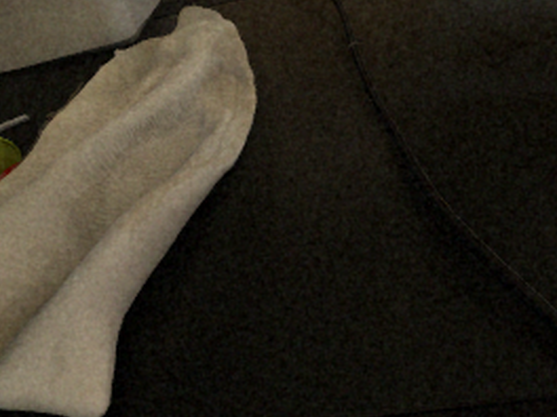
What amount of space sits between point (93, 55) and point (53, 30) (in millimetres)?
43

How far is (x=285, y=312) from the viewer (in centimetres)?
22.3

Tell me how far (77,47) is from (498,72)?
461mm

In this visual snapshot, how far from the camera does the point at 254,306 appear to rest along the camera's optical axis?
0.232 metres

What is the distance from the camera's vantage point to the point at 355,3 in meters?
0.492

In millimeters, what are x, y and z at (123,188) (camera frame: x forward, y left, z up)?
(299, 91, 12)

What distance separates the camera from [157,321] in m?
0.244

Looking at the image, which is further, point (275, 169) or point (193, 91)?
point (193, 91)

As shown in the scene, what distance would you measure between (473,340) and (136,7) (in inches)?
21.30

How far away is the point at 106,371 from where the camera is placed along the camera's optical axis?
0.696 feet

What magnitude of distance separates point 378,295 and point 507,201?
0.291 feet

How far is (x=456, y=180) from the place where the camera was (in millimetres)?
255

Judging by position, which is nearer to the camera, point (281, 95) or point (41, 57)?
point (281, 95)

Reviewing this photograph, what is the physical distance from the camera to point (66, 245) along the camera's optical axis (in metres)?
0.269

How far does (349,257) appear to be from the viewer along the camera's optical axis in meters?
0.236

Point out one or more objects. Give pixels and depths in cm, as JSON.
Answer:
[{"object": "cream cloth", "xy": [136, 156], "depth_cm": 31.5}, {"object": "black cable", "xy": [463, 232], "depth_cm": 20.4}]

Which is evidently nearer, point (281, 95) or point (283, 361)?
point (283, 361)

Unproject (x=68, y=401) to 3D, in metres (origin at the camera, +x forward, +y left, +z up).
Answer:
(0.201, 0.084, -0.079)
